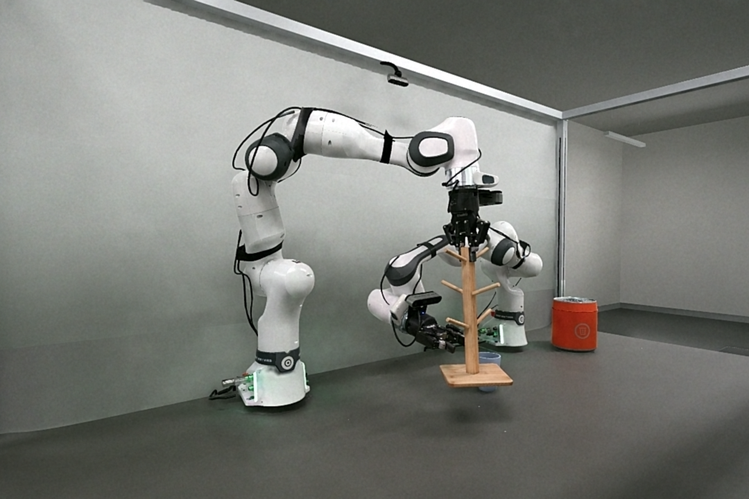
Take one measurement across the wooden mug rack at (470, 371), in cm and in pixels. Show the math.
True size ≈ 30.5 cm
Opposite edges: (472, 262), (476, 386)
Size in pixels = √((476 − 472)² + (386 − 262)²) = 124 px
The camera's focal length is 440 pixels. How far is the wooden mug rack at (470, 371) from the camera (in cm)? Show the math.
Distance from the camera = focal length × true size ÷ size in pixels = 440 × 30.5 ÷ 124 = 108.2 cm
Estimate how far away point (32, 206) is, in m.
1.056
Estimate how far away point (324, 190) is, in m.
1.550
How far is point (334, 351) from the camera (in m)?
1.587
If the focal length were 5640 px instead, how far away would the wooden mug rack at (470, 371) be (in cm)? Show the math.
Distance from the camera = focal length × true size ÷ size in pixels = 5640 × 30.5 ÷ 124 = 1387.3 cm
